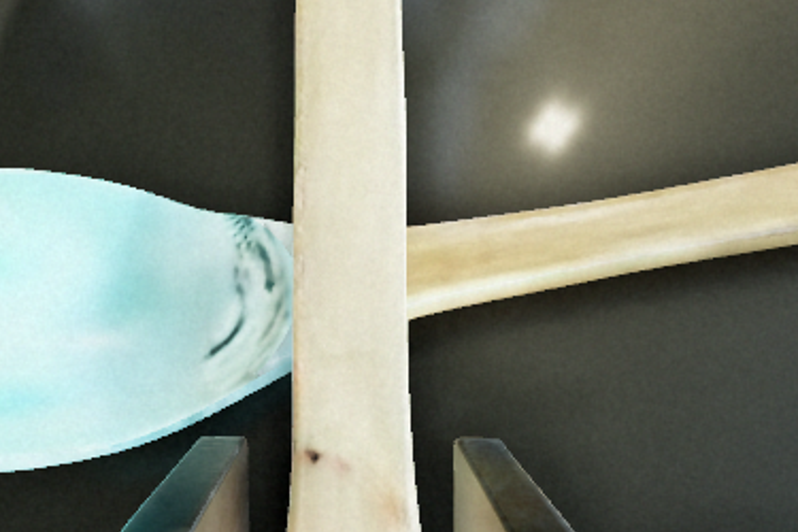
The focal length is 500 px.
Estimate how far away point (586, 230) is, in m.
0.102
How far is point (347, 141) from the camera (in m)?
0.103
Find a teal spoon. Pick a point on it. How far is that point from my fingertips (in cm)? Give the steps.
Where the fingertips would meet: at (349, 496), depth ~ 8.1 cm
Teal spoon: at (118, 322), depth ~ 10.9 cm
Ahead = object depth - fingertip depth = 10.9 - 8.1 = 2.8 cm
Right of the fingertips ~ -5.1 cm
Down from the fingertips ~ -2.7 cm
Straight-line distance = sqrt(ahead**2 + right**2 + down**2) = sqrt(2.8**2 + (-5.1)**2 + (-2.7)**2) = 6.4 cm
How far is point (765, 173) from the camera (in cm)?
10.4
